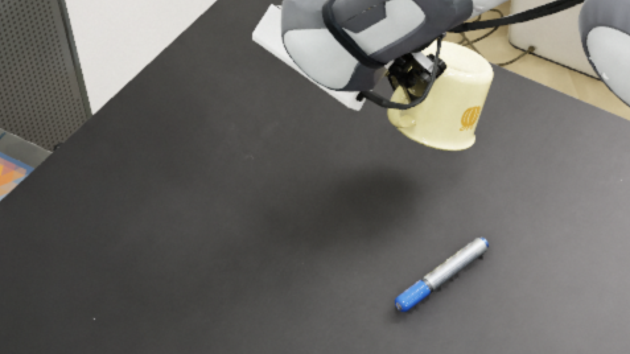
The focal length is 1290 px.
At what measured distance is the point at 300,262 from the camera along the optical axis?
1389mm

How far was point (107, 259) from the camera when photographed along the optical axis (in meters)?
1.402

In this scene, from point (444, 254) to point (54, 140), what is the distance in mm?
994

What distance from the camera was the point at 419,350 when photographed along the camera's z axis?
4.290 ft

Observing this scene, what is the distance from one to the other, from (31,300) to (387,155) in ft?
1.407

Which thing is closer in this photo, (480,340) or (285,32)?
(285,32)

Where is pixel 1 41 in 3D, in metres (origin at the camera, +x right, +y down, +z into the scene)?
(-0.472, -0.204, 1.972)

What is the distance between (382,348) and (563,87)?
141.5 cm

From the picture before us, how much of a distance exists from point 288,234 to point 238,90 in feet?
0.771

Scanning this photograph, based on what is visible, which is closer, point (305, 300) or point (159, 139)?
point (305, 300)

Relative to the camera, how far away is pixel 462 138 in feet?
4.480

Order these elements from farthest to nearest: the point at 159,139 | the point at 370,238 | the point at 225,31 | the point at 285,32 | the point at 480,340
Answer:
the point at 225,31 → the point at 159,139 → the point at 370,238 → the point at 480,340 → the point at 285,32

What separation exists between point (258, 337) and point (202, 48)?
445 millimetres

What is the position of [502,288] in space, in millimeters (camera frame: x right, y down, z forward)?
(197, 117, 1355)

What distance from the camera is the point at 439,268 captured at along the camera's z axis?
1.353 meters

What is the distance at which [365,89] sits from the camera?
1.036 metres

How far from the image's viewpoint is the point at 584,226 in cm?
140.7

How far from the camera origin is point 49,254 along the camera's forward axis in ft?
4.625

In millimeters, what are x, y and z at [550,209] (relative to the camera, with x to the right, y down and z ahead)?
(260, 36, 1425)

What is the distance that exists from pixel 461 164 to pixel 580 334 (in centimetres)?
26.0

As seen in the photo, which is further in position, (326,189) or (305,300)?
(326,189)

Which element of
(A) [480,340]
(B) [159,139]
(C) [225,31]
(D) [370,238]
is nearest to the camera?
(A) [480,340]

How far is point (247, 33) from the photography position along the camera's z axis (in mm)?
1635
